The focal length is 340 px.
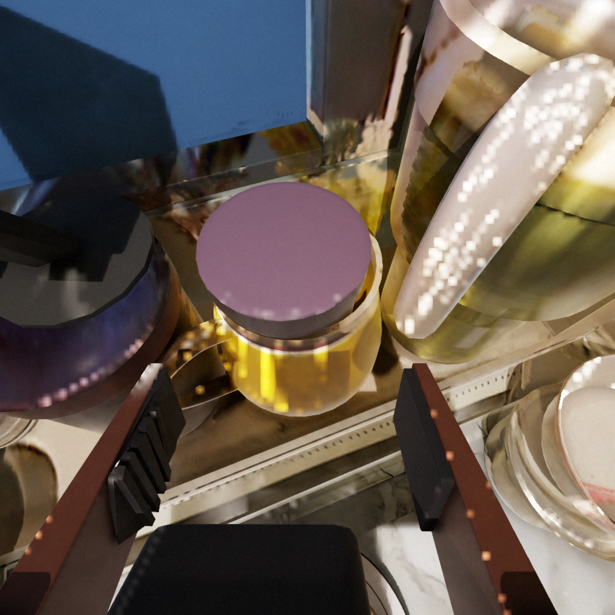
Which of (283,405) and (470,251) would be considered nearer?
(470,251)

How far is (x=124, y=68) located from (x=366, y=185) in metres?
0.127

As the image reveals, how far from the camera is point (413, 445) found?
0.096m

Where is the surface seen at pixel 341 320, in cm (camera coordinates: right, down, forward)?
(1.3, 0.4, 12.9)

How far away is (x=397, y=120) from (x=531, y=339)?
166 mm

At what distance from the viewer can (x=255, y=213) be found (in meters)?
0.123

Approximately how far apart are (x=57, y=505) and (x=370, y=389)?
16.7 cm

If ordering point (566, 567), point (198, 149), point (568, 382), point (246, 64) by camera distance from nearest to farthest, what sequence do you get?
1. point (246, 64)
2. point (198, 149)
3. point (568, 382)
4. point (566, 567)

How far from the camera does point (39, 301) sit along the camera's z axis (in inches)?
4.43

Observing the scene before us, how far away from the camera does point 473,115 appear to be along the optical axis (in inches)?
3.25

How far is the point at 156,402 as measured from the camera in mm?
97

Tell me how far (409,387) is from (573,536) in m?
0.215

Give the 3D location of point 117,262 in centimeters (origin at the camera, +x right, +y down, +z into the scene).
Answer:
(-6.8, -1.6, 12.0)

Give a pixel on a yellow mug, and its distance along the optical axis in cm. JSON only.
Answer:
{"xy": [290, 373], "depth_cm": 14.4}

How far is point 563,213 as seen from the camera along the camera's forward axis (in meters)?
0.085

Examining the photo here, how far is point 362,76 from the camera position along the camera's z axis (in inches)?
5.61

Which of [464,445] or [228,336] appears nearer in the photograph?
[464,445]

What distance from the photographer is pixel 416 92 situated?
10.4 centimetres
